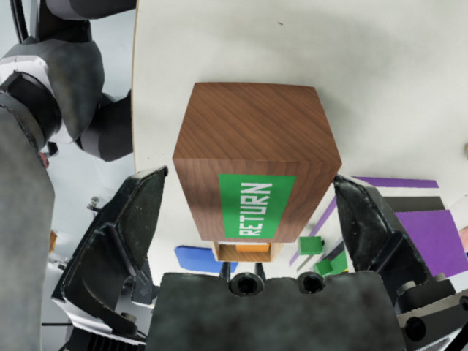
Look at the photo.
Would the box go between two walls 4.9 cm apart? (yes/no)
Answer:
No
